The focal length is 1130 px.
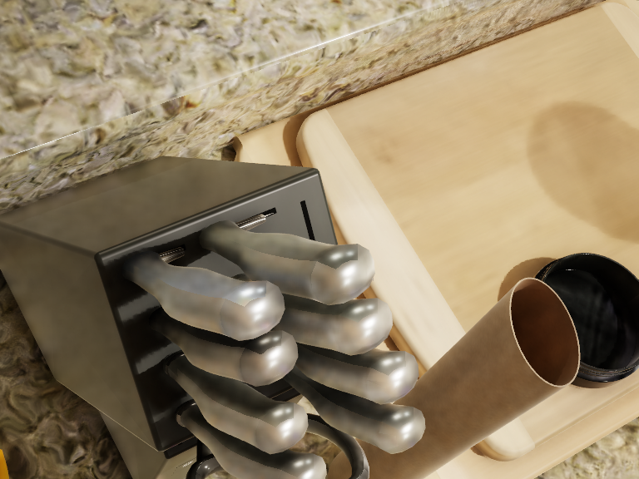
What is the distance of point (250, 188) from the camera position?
589 mm

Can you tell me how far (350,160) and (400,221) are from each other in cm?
5.8

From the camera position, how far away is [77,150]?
70.2 cm

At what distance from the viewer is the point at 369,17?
78.6 centimetres

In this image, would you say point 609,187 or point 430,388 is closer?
point 430,388

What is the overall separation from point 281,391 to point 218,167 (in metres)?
0.149

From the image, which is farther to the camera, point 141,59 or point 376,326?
point 141,59

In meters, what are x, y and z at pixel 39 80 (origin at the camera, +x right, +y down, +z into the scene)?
(-0.172, -0.098, 0.695)

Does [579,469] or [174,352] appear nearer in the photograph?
[174,352]

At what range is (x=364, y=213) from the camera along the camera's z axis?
2.664ft

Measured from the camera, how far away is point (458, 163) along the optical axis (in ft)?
2.800

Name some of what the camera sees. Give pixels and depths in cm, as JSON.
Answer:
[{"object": "knife", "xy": [287, 428], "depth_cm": 47.2}]

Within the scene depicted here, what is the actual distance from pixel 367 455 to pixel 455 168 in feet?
0.854

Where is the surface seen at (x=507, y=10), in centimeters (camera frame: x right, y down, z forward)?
(15.0, -18.3, 90.4)

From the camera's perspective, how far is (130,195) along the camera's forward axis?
0.669 meters

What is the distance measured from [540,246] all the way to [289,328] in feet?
1.272

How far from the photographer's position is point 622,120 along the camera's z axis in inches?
36.04

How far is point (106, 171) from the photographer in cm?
77.3
